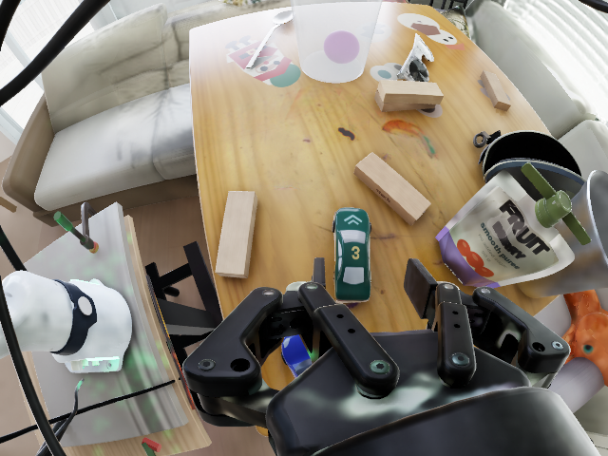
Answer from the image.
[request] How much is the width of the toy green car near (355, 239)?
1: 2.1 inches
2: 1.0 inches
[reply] 2
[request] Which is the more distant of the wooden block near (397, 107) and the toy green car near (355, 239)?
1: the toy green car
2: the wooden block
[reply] 2
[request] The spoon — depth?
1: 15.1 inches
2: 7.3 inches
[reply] 1
